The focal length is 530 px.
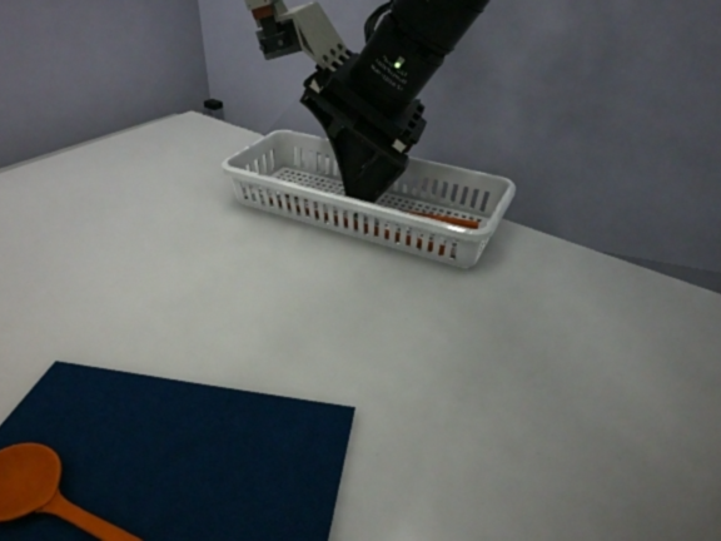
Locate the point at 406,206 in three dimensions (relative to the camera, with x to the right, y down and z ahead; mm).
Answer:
(44, -63, 514)

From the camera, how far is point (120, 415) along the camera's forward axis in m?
0.31

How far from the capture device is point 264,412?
0.31 meters

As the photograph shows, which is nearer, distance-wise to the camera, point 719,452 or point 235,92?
point 719,452

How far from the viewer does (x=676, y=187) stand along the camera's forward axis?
18.24 inches

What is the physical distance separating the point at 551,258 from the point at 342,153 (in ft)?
0.67

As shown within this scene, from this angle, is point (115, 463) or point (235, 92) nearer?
point (115, 463)

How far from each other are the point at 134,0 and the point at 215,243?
0.40m

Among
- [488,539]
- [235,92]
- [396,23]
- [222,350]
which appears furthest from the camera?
[235,92]

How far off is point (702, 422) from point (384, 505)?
7.99 inches

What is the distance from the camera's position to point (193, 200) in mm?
525

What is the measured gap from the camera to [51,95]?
0.61 metres

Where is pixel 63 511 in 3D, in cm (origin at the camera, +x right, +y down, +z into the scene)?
(-14.5, 11.7, 25.2)

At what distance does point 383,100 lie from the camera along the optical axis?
41.1cm

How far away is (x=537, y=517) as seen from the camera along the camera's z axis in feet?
0.89

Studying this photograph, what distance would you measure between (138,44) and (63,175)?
22.5cm

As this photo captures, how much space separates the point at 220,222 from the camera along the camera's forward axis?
0.49 metres
